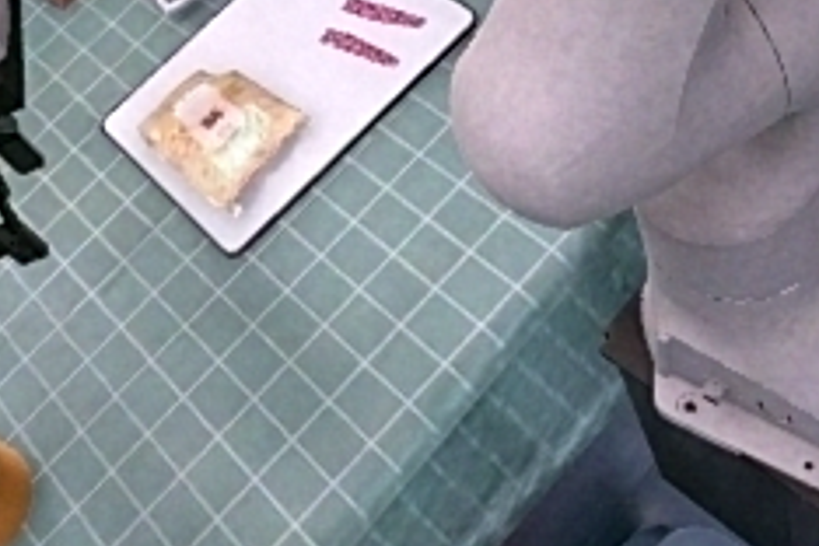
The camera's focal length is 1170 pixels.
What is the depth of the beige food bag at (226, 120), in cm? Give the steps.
Real size ≈ 10.4 cm
Edge pixels: (182, 177), (255, 83)
Size in pixels = sqrt((255 - 182)^2 + (177 - 83)^2) = 119 px
Distance from the camera = focal length * real size / size in pixels = 1170 * 10.4 / 119 = 102.3 cm
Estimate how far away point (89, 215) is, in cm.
105.7
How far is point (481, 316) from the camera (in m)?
0.867
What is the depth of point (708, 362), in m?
0.717
